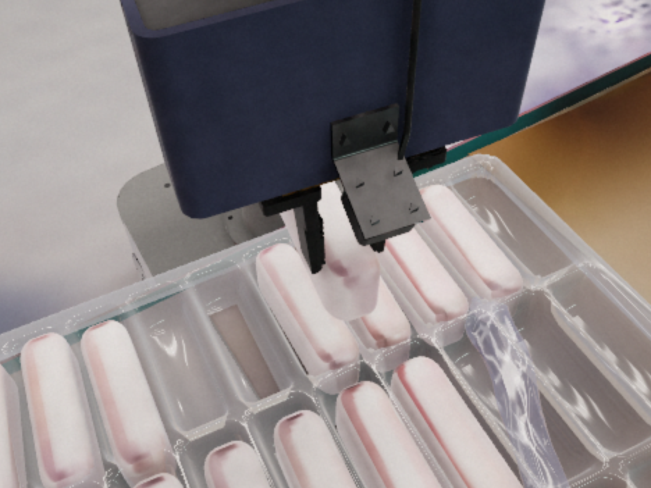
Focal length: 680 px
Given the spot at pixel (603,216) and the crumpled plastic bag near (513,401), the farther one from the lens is the spot at pixel (603,216).
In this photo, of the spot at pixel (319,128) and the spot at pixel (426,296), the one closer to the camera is the spot at pixel (319,128).
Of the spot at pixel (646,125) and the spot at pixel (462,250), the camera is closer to the spot at pixel (462,250).
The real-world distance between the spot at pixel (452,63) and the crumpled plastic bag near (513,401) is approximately 0.216 metres.
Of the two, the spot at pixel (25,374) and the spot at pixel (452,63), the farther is the spot at pixel (25,374).
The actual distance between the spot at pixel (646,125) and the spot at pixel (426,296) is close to 0.285 metres.
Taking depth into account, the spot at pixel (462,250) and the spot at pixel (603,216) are 0.133 metres apart.
